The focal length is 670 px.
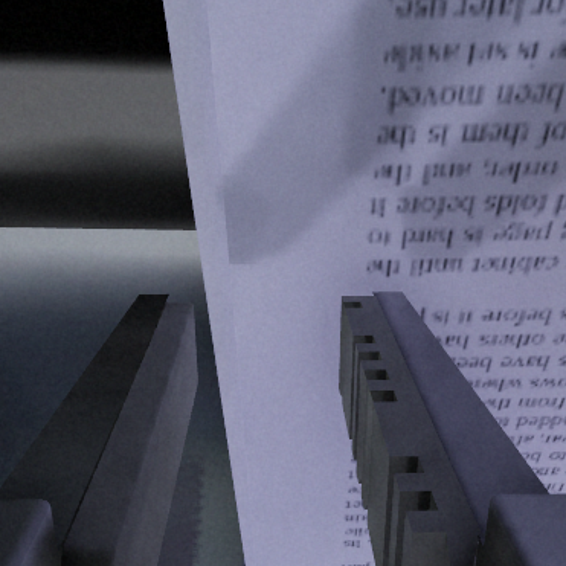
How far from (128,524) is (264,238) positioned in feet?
0.179

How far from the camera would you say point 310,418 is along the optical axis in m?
0.114

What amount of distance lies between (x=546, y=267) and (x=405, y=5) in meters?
0.042

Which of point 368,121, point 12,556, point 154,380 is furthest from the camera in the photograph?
point 368,121

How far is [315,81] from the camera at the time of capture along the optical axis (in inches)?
3.08

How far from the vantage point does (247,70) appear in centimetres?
7.7

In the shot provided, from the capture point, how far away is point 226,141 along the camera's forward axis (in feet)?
0.271

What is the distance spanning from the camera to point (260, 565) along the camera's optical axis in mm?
144

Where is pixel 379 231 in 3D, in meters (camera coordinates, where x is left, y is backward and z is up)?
(-0.013, -0.091, 0.007)

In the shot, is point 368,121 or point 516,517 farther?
point 368,121

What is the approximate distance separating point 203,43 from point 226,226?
23 millimetres

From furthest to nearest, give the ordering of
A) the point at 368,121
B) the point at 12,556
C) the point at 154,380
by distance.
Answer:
the point at 368,121 → the point at 154,380 → the point at 12,556

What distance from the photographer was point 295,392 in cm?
11.0

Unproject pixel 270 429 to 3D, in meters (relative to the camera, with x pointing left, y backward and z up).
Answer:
(0.002, -0.116, -0.026)

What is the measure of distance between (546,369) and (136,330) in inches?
2.75

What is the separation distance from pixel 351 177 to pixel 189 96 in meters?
0.022

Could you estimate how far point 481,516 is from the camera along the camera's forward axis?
0.040 meters

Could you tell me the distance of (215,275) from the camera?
0.097 m

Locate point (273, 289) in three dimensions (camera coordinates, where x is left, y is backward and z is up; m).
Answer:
(0.001, -0.097, -0.001)

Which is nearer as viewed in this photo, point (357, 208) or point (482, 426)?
point (482, 426)

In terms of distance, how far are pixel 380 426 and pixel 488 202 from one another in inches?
1.89

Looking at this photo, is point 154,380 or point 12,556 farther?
point 154,380

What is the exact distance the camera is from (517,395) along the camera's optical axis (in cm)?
11.1
